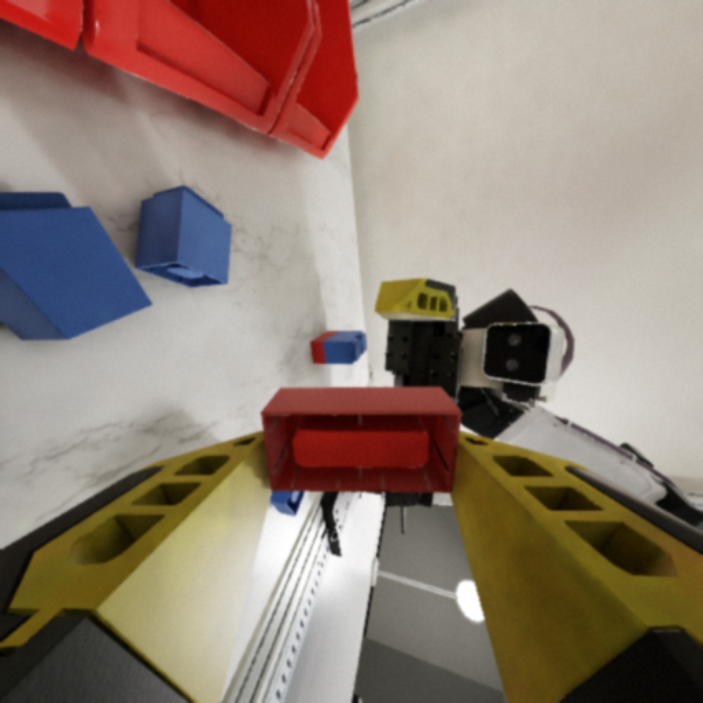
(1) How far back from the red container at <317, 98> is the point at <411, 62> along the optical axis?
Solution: about 18.6 centimeters
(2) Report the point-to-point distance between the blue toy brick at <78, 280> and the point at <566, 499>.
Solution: about 16.0 centimeters
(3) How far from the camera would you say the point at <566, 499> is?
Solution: about 5.3 centimeters
